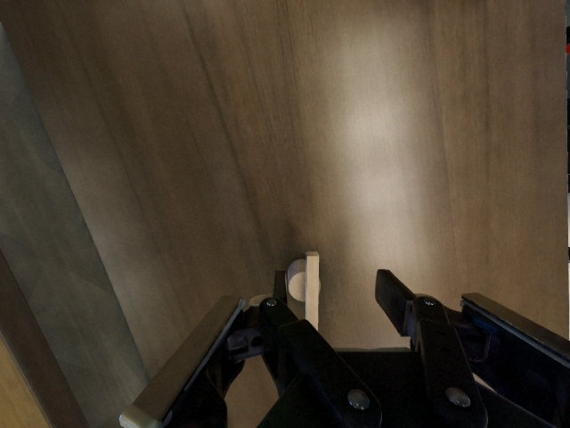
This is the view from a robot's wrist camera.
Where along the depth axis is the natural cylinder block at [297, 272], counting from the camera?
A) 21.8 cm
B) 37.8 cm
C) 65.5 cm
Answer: A)
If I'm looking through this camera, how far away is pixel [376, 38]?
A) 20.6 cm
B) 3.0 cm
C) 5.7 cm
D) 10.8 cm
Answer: A)
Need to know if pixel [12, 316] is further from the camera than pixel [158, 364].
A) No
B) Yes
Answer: A)
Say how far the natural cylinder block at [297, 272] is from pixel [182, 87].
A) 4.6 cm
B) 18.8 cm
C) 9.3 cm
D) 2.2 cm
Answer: B)
